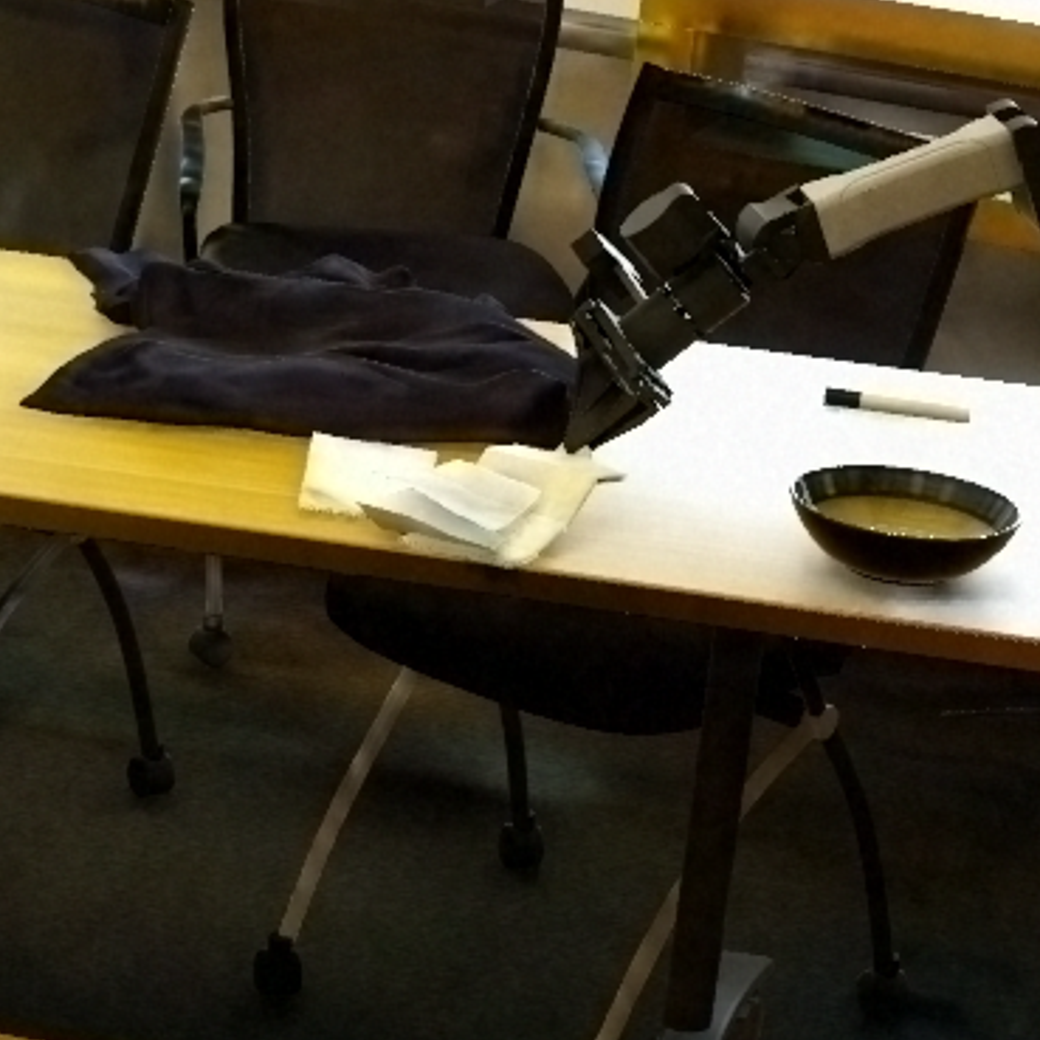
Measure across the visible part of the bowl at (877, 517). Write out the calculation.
Actual size ≈ 18.3 cm
Edges: (803, 525), (1019, 525)
Size in the image = 1019 − 803 = 216 px
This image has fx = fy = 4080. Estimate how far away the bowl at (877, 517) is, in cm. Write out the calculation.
Distance from the camera = focal length × actual size ÷ size in the image = 4080 × 18.3 ÷ 216 = 345.7 cm
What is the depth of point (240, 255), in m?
5.249
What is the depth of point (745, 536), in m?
3.581
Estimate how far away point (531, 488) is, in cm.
353.0
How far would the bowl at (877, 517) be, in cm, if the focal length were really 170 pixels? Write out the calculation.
Distance from the camera = focal length × actual size ÷ size in the image = 170 × 18.3 ÷ 216 = 14.4 cm
